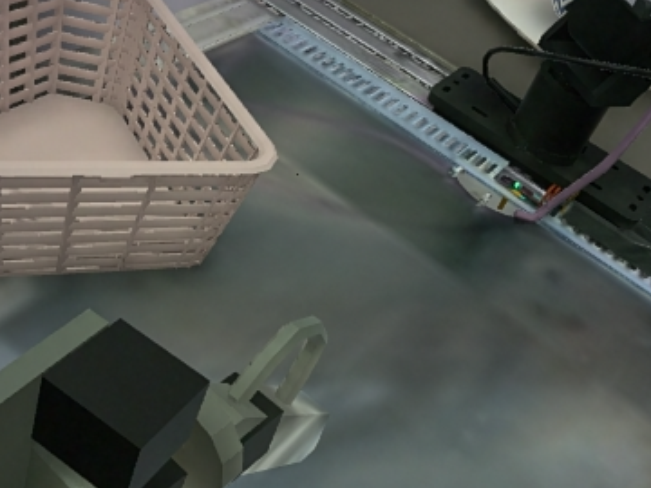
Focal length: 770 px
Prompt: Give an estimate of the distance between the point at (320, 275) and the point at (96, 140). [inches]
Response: 7.2 inches

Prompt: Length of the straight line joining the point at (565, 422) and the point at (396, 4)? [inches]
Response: 18.5 inches

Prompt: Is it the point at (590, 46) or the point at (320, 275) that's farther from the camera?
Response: the point at (590, 46)

